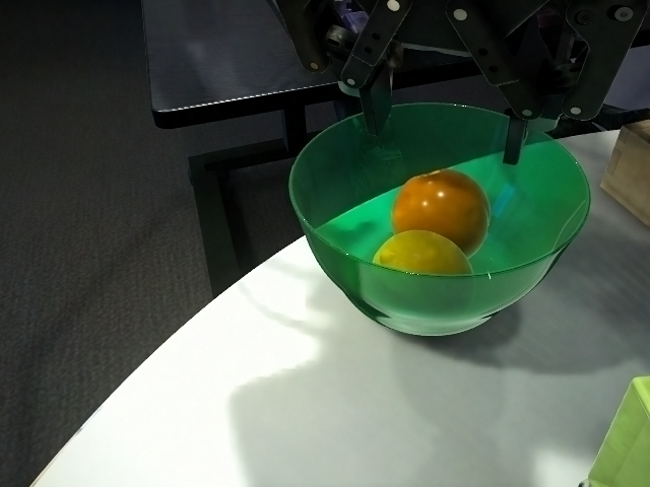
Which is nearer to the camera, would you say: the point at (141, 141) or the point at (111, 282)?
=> the point at (111, 282)
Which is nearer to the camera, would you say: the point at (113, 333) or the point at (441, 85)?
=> the point at (113, 333)
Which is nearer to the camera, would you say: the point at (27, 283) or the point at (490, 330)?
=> the point at (490, 330)
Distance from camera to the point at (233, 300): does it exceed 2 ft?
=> nope
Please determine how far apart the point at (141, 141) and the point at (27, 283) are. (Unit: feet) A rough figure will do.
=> 2 ft
